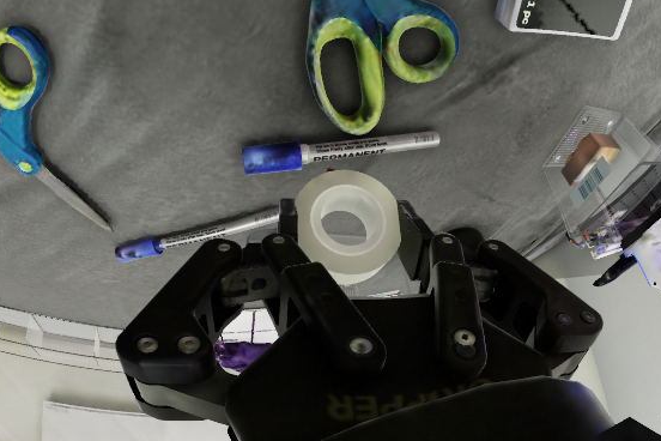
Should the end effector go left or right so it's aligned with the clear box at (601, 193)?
right

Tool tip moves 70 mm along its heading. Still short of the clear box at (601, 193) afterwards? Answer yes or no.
No

